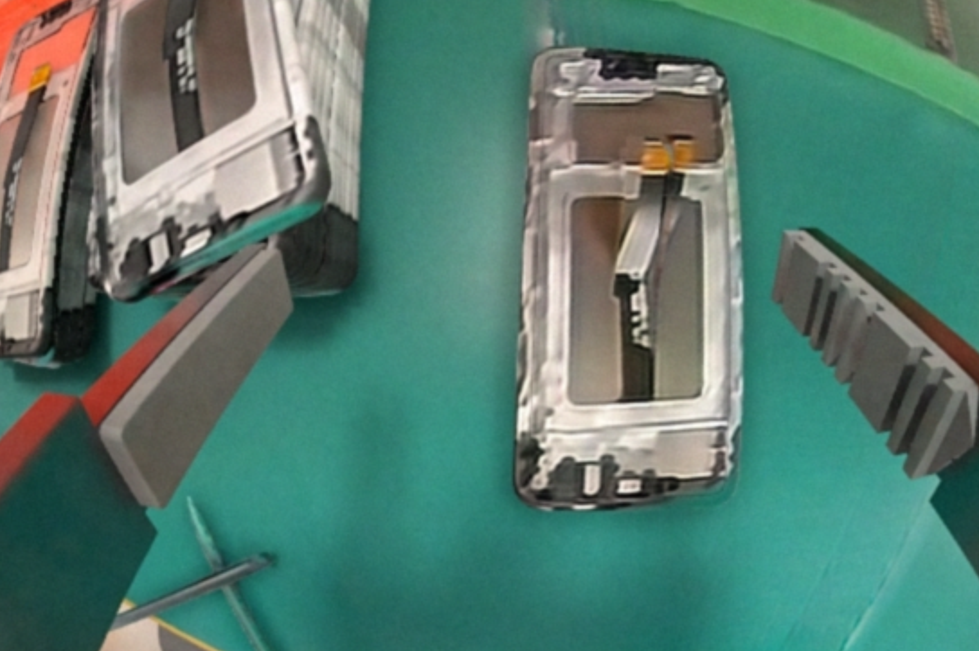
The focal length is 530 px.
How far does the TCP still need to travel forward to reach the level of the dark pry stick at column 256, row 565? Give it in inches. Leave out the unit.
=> 0.9
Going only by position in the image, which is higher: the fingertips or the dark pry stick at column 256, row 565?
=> the fingertips
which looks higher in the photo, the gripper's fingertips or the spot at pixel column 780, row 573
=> the gripper's fingertips
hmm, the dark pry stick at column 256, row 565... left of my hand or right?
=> left
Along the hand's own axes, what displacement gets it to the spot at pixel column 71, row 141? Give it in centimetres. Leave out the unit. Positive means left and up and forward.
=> 17.8, 1.9, 9.0
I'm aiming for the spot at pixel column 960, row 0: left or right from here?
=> right
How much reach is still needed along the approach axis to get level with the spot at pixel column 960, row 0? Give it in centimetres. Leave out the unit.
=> 18.5
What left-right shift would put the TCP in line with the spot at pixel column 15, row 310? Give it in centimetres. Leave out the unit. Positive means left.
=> 19.6
